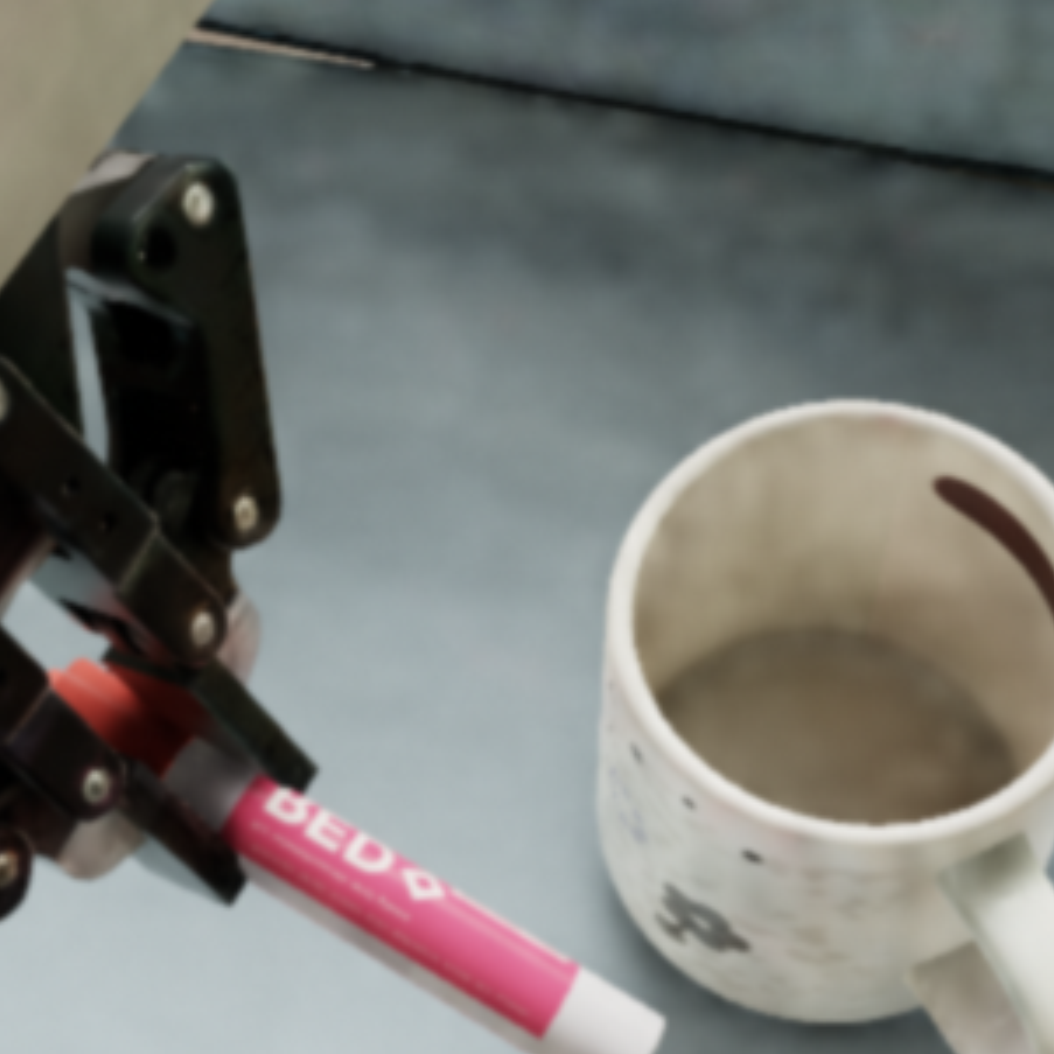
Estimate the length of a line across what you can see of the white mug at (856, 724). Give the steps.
True span: about 12.7 cm
Edges: (830, 402), (881, 1018)
Span in the image = sqrt((881 - 830)^2 + (1018 - 402)^2) = 618 px
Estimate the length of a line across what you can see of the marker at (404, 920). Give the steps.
True span: about 1.7 cm
Edges: (379, 962), (433, 875)
Span in the image = sqrt((433 - 379)^2 + (962 - 875)^2) = 102 px
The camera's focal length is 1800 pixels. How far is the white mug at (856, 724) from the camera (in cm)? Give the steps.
Depth = focal length * true span / span in the image = 1800 * 12.7 / 618 = 37.0 cm
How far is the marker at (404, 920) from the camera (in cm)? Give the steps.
Depth = focal length * true span / span in the image = 1800 * 1.7 / 102 = 30.0 cm
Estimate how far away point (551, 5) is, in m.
0.483
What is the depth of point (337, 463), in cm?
45.5
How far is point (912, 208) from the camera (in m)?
0.476
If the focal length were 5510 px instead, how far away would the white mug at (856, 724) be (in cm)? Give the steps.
Depth = focal length * true span / span in the image = 5510 * 12.7 / 618 = 113.2 cm
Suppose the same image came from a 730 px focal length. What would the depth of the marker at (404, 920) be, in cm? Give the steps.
Depth = focal length * true span / span in the image = 730 * 1.7 / 102 = 12.2 cm
